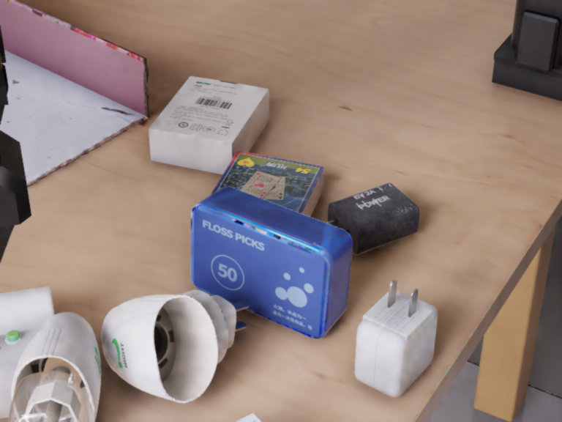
viewer distance to the blue plastic box at (233, 255):
28.1 in
camera proximity the white carton box at (225, 129) vs the white charger plug at (398, 316):
The white charger plug
the surface at (178, 385) → the black charger plug at (363, 211) length:
6.9 in
the white plug-in vaporizer at (152, 332) → the blue plastic box at (233, 255) length:
3.9 in
spatial distance the white carton box at (225, 129) to the white charger plug at (398, 316):
9.0 in
3D dist the surface at (466, 272) to the surface at (503, 405):
18.5 in
the surface at (466, 272) distance to camera:
30.1 in
